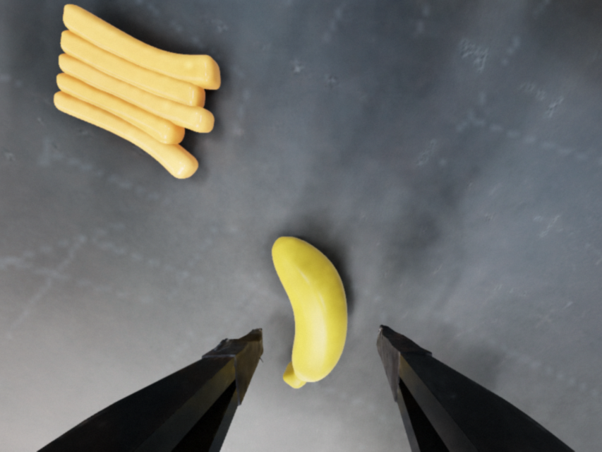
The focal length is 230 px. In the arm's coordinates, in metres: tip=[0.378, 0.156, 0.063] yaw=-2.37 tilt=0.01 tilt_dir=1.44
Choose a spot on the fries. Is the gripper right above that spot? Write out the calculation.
Fries: pixel (134, 92)
Where the gripper would land: (324, 305)
Offset right in the image ≈ -0.080 m
Offset up in the image ≈ 0.114 m
Image right, in the arm's axes = (cos(yaw), sin(yaw)) = (cos(-2.37), sin(-2.37)) = (-0.717, -0.697)
Image up, in the arm's axes = (-sin(yaw), cos(yaw)) = (0.697, -0.717)
Move = offset right · image right + offset up · image up = -0.080 · (-0.717, -0.697) + 0.114 · (0.697, -0.717) = (0.137, -0.026) m
New position = tip + move = (0.378, 0.156) + (0.137, -0.026) = (0.515, 0.130) m
Length of the move = √(0.137² + (-0.026)²) = 0.139 m
Lined up (within 0.02 m)? 0.139 ≥ 0.02, so no
